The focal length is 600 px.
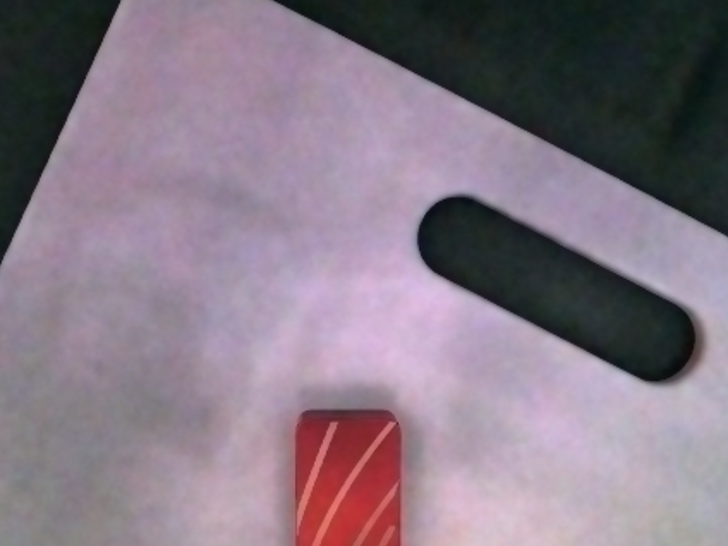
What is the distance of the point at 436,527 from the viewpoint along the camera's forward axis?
0.521 ft

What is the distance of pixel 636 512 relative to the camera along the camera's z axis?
6.38 inches

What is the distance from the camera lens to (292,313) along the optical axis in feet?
0.513

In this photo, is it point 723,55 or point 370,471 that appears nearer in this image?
point 370,471

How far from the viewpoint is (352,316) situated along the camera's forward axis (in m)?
0.157

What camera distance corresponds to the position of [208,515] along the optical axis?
0.155m

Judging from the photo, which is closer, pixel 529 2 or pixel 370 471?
pixel 370 471

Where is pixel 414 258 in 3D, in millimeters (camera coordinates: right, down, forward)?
(13, -3, 158)

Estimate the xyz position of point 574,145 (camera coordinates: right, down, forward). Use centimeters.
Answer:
(5.6, -3.4, 16.8)

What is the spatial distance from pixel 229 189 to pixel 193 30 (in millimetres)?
42

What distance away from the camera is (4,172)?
0.520ft

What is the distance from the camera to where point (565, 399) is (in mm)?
161

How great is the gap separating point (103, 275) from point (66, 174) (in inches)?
1.11

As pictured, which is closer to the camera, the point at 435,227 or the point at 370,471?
the point at 370,471

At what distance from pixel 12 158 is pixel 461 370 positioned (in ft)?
0.442

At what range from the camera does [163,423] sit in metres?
0.154

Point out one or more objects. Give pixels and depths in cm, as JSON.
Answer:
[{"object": "toy salmon slice", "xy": [357, 515], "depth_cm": 14.5}]

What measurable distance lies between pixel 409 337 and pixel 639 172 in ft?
0.252
